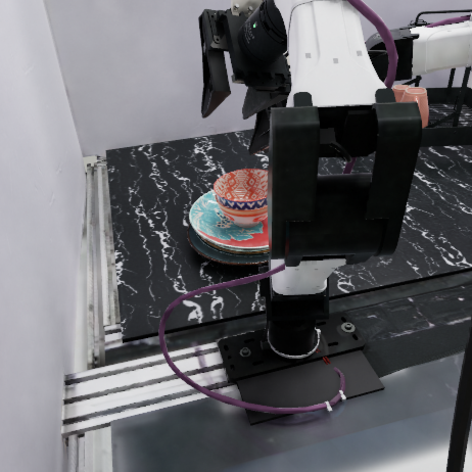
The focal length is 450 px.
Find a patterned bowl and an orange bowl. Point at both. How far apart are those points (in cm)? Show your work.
Patterned bowl: at (232, 186), depth ≈ 85.1 cm
Orange bowl: at (262, 213), depth ≈ 78.1 cm
Gap across the image ≈ 7.2 cm
Depth gap = 85.1 - 78.1 = 7.0 cm
Total distance = √(gap across the image² + depth gap²) = √(7.2² + 7.0²) = 10.0 cm
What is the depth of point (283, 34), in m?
0.483
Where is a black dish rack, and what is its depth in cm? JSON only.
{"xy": [471, 100], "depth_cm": 129.5}
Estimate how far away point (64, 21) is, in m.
1.040
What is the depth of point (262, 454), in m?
0.521
